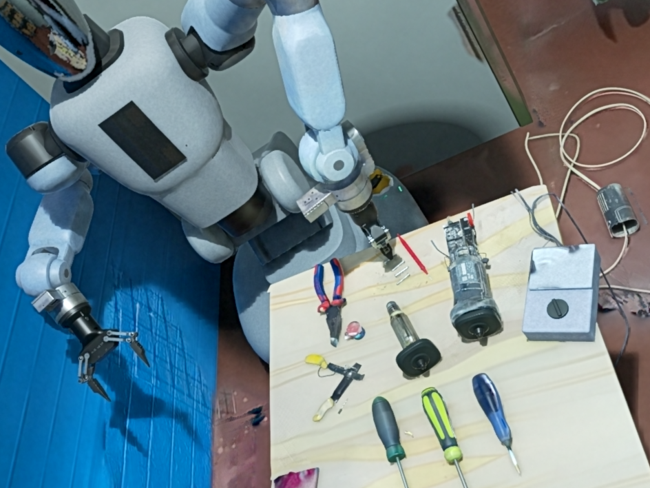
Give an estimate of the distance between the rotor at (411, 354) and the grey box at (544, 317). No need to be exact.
Approximately 0.2 m.
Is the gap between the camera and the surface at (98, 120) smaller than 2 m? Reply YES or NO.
YES.
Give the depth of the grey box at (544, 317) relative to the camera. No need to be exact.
Approximately 1.1 m.
